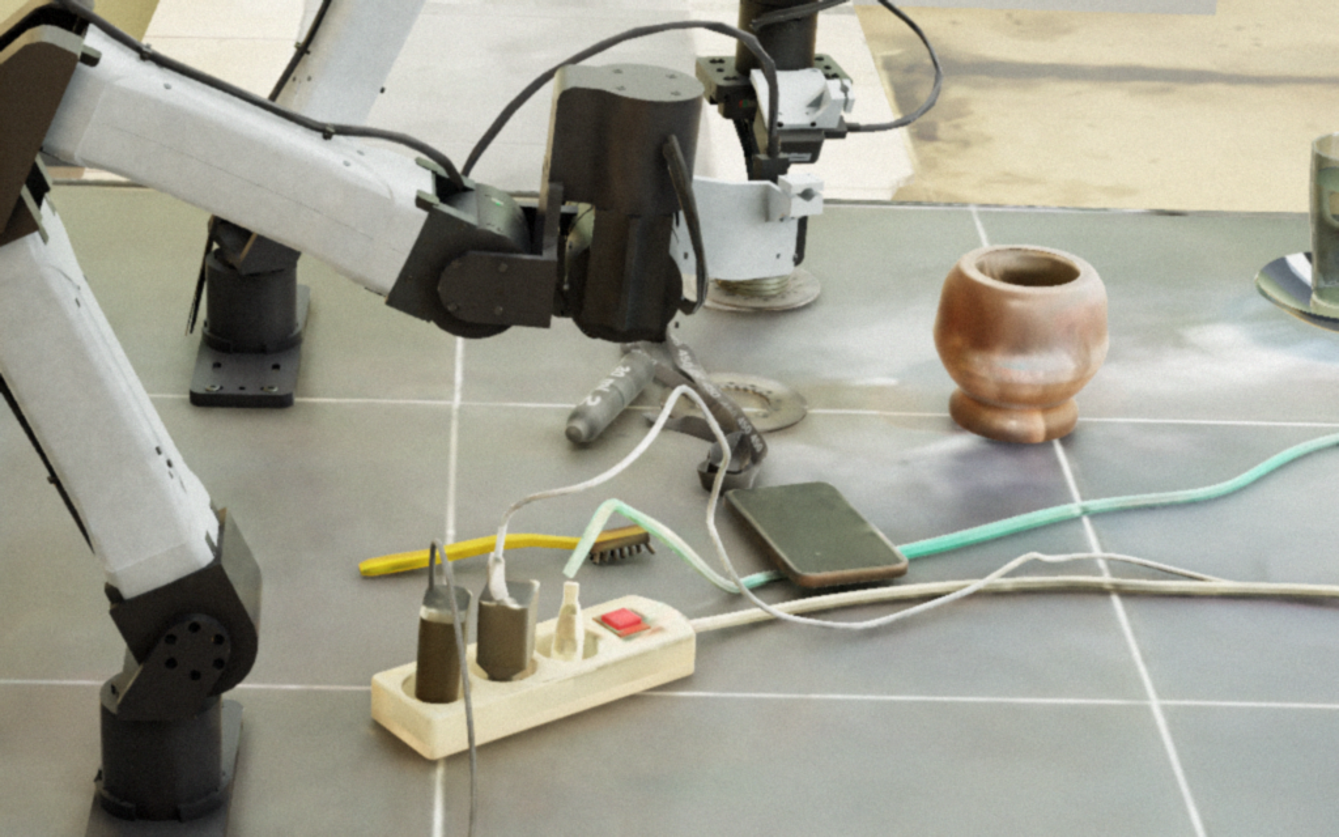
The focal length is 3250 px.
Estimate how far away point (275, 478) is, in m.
2.08
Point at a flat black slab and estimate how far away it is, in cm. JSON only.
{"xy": [824, 544], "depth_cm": 198.5}
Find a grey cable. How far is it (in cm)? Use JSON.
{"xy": [447, 573], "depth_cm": 169.0}
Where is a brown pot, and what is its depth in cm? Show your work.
Pixel: (1044, 343)
Endpoints: (1020, 244), (1020, 443)
Size in pixels = 443 - 244 = 199 px
Physical size ≈ 13.9 cm
Depth = focal length × physical size / size in pixels = 3250 × 13.9 / 199 = 227.0 cm
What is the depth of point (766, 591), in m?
1.96
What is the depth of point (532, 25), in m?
3.33
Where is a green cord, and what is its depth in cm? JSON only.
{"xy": [1249, 475], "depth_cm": 213.0}
